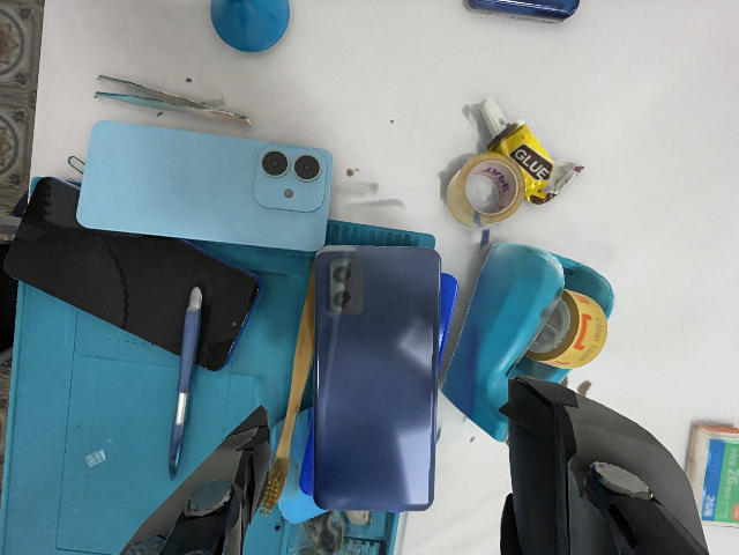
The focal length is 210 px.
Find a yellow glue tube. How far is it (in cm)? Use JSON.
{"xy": [540, 183], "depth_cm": 15.0}
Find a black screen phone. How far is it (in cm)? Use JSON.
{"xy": [158, 290], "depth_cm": 14.8}
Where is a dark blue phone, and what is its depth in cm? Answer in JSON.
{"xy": [363, 301], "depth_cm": 12.7}
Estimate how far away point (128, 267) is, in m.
0.147
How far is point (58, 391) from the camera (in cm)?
15.9
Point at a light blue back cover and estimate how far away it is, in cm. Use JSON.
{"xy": [207, 204], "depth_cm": 14.7}
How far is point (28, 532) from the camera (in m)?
0.163
